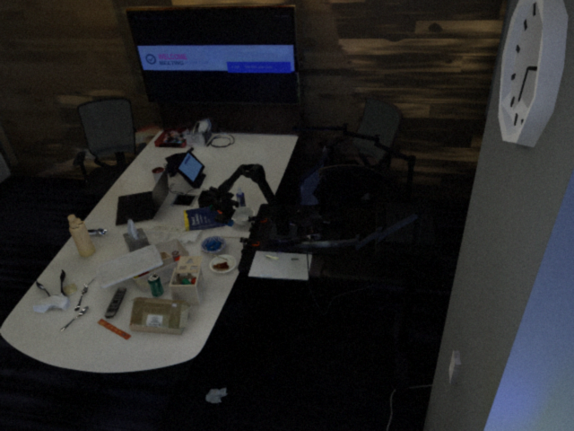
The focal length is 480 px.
depth of the white bin lid located at 111,272
Answer in metres.
Answer: Around 2.54 m
Checking: how far is the white rectangular panel located at 278,266 from my camera right now? Answer in metres.
Answer: Around 2.45 m
How far off is pixel 181,111 from whoever took this picture? Answer in metres.
Answer: Around 4.02 m
Check whether the tv remote located at 112,312 lies at a greater depth than the chair located at 117,120. Write 1 for yes and 0 for no.
Answer: 0
Less than 7 m from the camera: is that where pixel 252,122 is? Write 1 for yes and 0 for no.
Answer: 1
Does the wooden shape sorter box located at 190,292 lie farther from the camera than pixel 342,324? Write 1 for yes and 0 for no.
Answer: 0
Tell me how far into the scene pixel 74,239 sits, measured from the camera. Answer in metres.
Answer: Around 2.76 m
Which object has the greater depth, pixel 343,148 or the brown cardboard box located at 148,309?
Answer: Pixel 343,148
